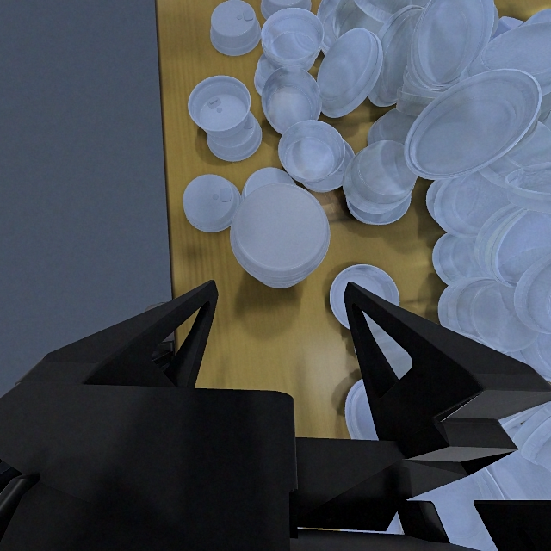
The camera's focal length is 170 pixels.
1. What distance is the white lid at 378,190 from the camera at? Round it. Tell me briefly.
Roughly 0.20 meters.
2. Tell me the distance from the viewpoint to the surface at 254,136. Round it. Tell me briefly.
I'd estimate 0.25 meters.
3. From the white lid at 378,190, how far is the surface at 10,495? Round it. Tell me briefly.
Best guess: 0.27 meters.
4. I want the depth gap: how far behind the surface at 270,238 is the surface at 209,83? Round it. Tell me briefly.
It's 0.11 meters farther away.
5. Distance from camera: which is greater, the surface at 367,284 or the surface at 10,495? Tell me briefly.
The surface at 367,284, it's more distant.
